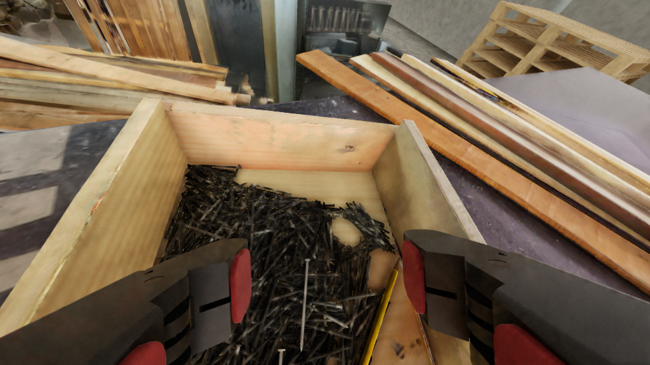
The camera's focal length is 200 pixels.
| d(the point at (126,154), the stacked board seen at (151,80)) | 0.783 m |
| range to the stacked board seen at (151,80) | 0.676 m |
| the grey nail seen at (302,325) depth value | 0.160 m |
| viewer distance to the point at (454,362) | 0.150 m |
